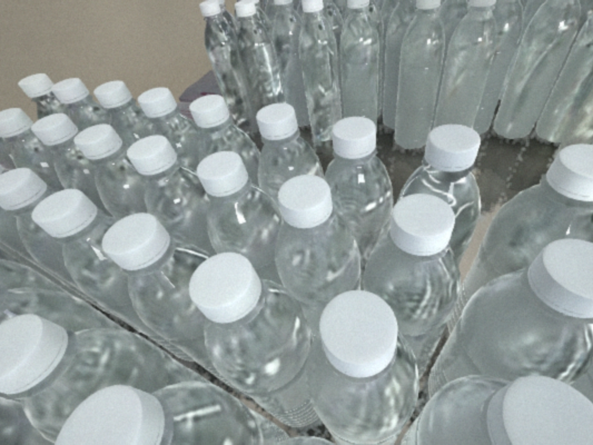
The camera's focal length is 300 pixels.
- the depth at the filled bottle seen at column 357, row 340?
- About 10.3 cm.
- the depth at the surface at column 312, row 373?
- About 13.5 cm.
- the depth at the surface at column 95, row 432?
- About 10.2 cm.
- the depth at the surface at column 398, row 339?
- About 13.0 cm.
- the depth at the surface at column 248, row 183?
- About 20.0 cm.
